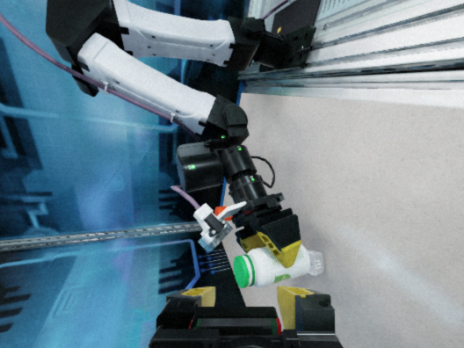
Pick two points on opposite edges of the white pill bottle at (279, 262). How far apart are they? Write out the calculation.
True size ~ 11.2 cm
Edges: (233, 272), (309, 257)
Size in the image = sqrt((309 - 233)**2 + (272 - 257)**2) = 77 px
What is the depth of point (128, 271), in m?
0.690
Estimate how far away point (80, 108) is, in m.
0.583
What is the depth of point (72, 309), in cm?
54.8
